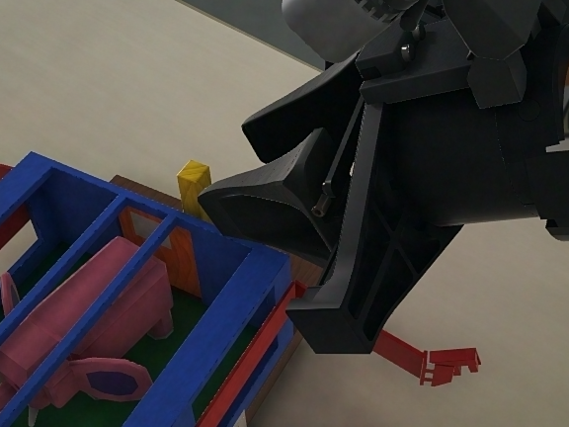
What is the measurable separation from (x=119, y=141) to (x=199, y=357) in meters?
0.220

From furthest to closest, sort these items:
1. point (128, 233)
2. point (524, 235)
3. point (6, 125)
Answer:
point (6, 125), point (524, 235), point (128, 233)

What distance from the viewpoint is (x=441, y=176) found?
252mm

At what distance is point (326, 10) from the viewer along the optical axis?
198 millimetres

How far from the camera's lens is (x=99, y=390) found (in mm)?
334

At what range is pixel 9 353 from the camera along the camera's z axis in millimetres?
322

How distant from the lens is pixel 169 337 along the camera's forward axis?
1.256 ft

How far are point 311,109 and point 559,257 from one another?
178 millimetres

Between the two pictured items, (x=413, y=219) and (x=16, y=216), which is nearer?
(x=413, y=219)

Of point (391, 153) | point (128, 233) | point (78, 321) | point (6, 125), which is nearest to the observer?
point (391, 153)

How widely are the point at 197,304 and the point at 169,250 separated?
32 mm

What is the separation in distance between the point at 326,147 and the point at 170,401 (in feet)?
0.350

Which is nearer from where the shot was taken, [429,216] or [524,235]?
[429,216]

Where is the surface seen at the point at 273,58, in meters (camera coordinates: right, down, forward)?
(-0.007, -0.101, 0.543)

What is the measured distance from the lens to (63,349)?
1.022ft

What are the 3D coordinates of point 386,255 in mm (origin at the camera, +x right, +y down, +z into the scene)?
(30, 12, 248)

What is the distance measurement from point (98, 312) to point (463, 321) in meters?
0.177

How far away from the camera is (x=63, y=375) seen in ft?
1.051

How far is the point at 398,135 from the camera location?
0.843 ft

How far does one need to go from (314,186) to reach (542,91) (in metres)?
0.073

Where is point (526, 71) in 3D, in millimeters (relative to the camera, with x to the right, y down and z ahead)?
(68, -40, 234)

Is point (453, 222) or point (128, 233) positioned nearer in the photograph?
point (453, 222)

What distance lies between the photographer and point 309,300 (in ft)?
0.771
